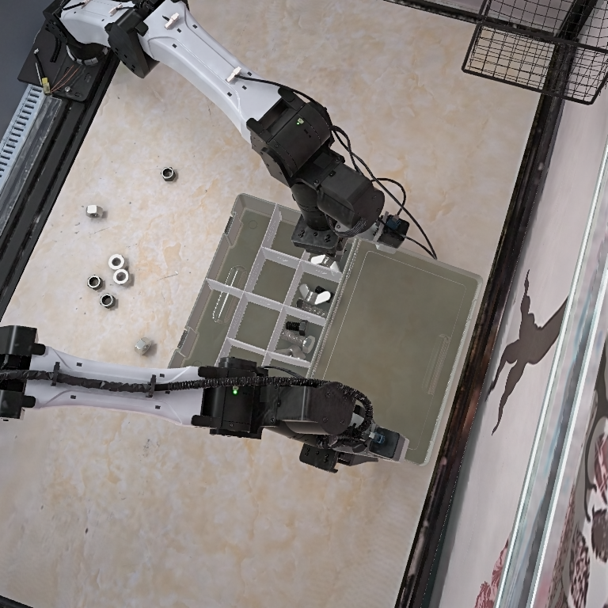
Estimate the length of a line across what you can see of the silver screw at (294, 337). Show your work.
Physical size ~ 5.1 cm
Edge pixels: (282, 331), (312, 346)
Size in pixels = sqrt((312 - 282)**2 + (346 - 331)**2) = 34 px
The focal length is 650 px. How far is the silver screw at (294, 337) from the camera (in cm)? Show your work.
Depth = focal length * physical size / size in pixels = 650 * 5.1 / 34 = 97.5 cm
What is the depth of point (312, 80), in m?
1.097
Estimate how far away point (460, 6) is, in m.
1.187
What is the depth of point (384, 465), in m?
0.938
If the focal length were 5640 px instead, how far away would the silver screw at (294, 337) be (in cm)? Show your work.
Depth = focal length * physical size / size in pixels = 5640 * 5.1 / 34 = 846.0 cm
